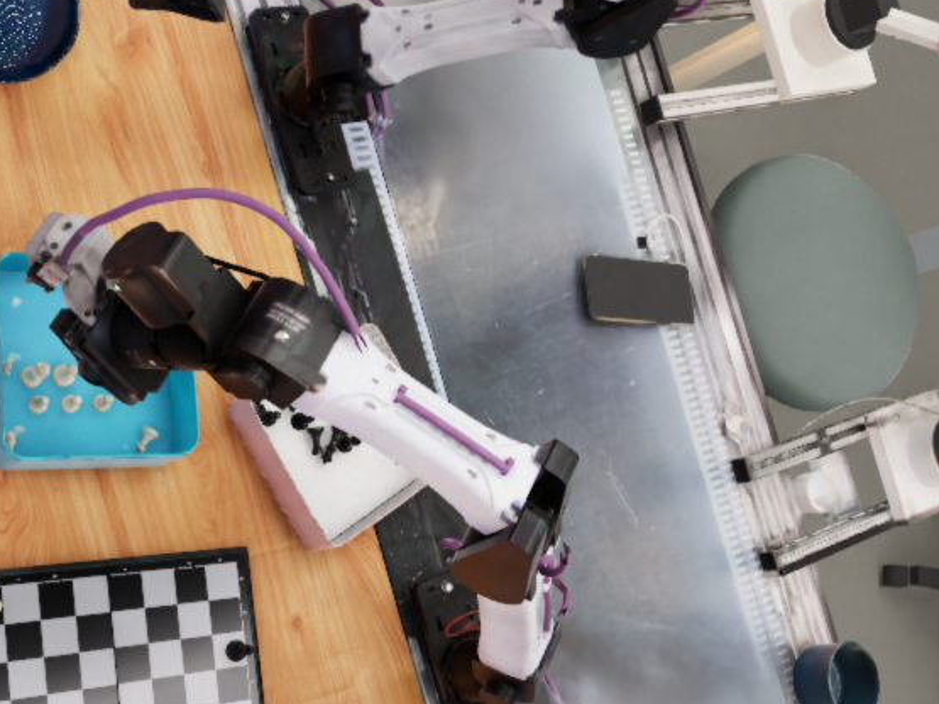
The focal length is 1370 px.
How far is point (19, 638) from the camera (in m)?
1.171
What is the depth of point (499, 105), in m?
1.586
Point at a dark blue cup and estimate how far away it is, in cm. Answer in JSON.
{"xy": [824, 676], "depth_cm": 161.4}
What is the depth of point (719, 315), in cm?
171.6
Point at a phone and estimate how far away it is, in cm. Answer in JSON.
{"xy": [628, 280], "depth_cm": 162.4}
